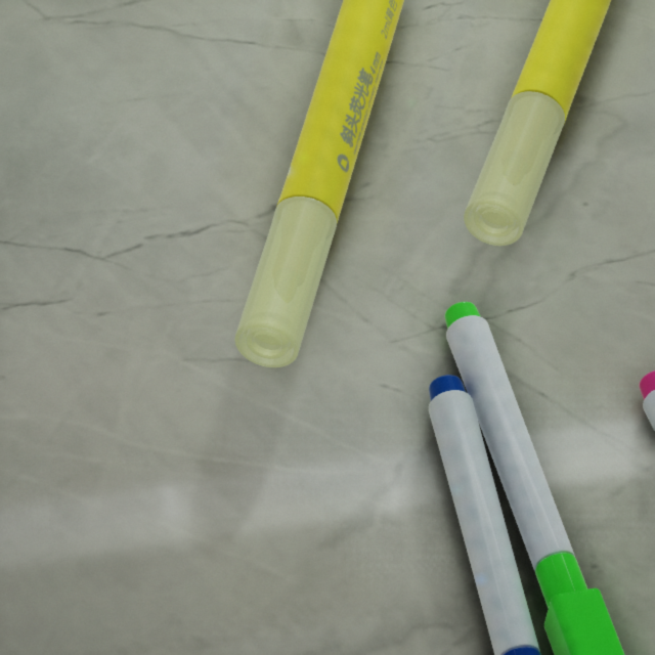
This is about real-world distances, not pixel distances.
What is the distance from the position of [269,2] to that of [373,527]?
17.2 centimetres

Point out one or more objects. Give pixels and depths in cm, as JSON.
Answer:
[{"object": "white pen", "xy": [476, 376], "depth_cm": 45.3}, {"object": "yellow marker", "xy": [541, 72], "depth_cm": 51.2}]

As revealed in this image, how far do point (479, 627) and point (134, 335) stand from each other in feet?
0.350

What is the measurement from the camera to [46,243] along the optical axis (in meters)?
0.482

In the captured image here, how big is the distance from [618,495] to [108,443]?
0.112m

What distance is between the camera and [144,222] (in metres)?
0.489

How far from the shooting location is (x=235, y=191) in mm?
498

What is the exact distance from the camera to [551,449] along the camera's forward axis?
1.484ft

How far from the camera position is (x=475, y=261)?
1.602 ft

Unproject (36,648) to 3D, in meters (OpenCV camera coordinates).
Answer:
(-0.059, 0.065, 0.409)

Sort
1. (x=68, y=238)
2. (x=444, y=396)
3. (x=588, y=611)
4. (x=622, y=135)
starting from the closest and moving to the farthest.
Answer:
(x=588, y=611) < (x=444, y=396) < (x=68, y=238) < (x=622, y=135)

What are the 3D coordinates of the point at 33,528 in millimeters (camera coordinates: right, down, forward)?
(-62, 42, 428)

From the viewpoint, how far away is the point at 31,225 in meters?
0.485

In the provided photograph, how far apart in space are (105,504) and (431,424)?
75 mm

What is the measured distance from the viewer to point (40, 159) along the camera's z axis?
50.0 cm

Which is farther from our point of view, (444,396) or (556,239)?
(556,239)

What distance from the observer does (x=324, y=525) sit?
17.10 inches
